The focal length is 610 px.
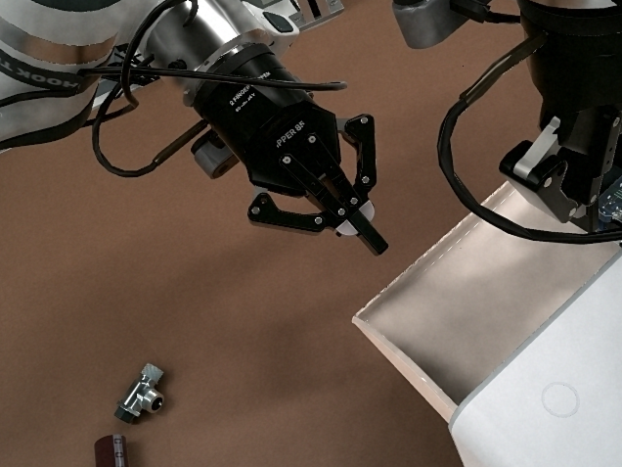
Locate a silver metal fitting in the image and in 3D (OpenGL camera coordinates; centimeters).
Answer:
[141, 399], at (-17.2, -16.8, -63.2)

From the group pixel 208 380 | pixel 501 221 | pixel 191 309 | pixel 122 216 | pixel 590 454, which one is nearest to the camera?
pixel 590 454

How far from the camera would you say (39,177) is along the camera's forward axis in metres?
0.924

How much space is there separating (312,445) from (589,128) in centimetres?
38.5

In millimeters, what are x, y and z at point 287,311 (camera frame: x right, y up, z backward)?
(-25, -83, -653)

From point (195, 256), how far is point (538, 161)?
503 mm

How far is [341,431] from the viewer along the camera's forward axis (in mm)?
564

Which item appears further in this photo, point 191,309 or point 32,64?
point 191,309

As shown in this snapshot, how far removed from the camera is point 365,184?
1.537 ft

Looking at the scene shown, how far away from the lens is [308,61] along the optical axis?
86.0 centimetres

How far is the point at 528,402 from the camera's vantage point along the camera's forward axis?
24.4 centimetres

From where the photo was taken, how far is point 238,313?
67.5cm

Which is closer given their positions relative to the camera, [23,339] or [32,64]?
[32,64]

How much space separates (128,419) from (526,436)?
492 millimetres

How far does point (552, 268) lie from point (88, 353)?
1.730 feet

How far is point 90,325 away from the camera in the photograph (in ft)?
2.419

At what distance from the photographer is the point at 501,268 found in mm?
432

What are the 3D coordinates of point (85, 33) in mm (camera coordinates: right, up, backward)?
(-149, 132, -408)
